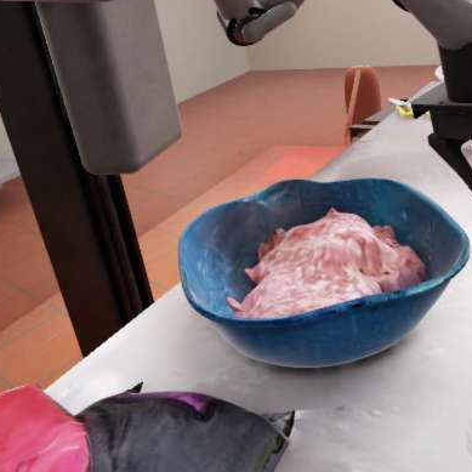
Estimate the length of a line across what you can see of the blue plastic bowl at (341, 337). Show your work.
Physical size ≈ 22.8 cm
Edge pixels: (179, 274), (462, 270)
Size in the image = √((462 − 179)² + (274 − 270)²) = 283 px
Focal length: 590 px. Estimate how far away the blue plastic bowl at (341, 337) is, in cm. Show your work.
Distance from the camera = focal length × physical size / size in the image = 590 × 22.8 / 283 = 47.5 cm
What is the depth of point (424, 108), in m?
0.466
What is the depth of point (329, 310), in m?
0.414
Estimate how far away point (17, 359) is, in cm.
187.2
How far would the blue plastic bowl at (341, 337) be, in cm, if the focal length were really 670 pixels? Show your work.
Distance from the camera = focal length × physical size / size in the image = 670 × 22.8 / 283 = 54.0 cm
